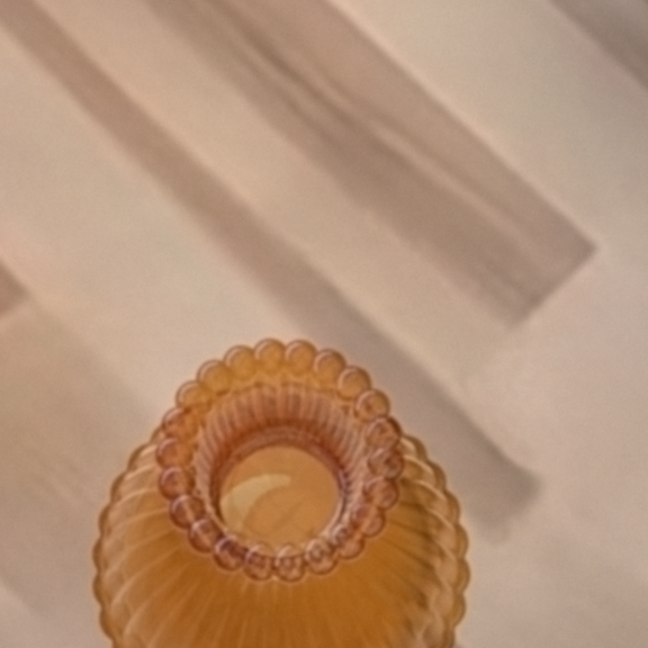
<question>How far off is the amber glass container at [306, 518] from whoever took this picture? [cm] Reply in plain English.</question>
<answer>Measured from the camera, the amber glass container at [306, 518] is 35.1cm away.</answer>
<question>Find the depth of pixel [207, 235]. [cm] Reply in plain English.</question>
<answer>The camera is separated from pixel [207, 235] by 43.5cm.</answer>
<question>Camera distance of pixel [143, 284]? [cm] Reply in plain English.</question>
<answer>The distance from the camera to pixel [143, 284] is 43.2cm.</answer>
<question>What's the depth to pixel [403, 349]? [cm] Reply in plain English.</question>
<answer>Pixel [403, 349] sits 42.9cm from the camera.</answer>
<question>Need depth of pixel [570, 210] from the camera. [cm] Reply in plain English.</question>
<answer>From the look of it, pixel [570, 210] is 43.8cm from the camera.</answer>
<question>Is pixel [476, 613] in excess of 100cm from the lens? (yes/no)</question>
<answer>No.</answer>
<question>Is pixel [644, 613] more distant from the camera than 50cm? (yes/no)</question>
<answer>No.</answer>
<question>In this picture, how far from the camera is pixel [462, 359]? [cm] Reply in plain English.</question>
<answer>The image puts pixel [462, 359] at a depth of 42.9cm.</answer>
